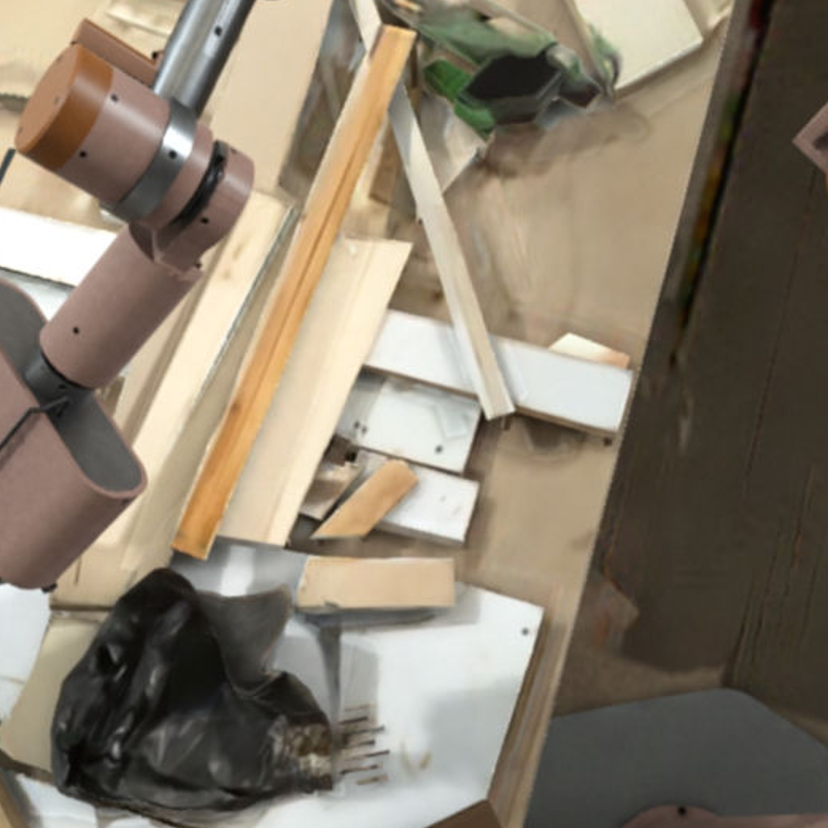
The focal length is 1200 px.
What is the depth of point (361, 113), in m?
1.03
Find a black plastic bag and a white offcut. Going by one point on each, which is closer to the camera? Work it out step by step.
Black plastic bag: at (142, 684), depth ≈ 87.3 cm
White offcut: at (442, 512), depth ≈ 96.1 cm
Compare the depths: 87.3 < 96.1
Closer: black plastic bag
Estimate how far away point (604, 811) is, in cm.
155.0
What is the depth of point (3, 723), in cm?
91.7
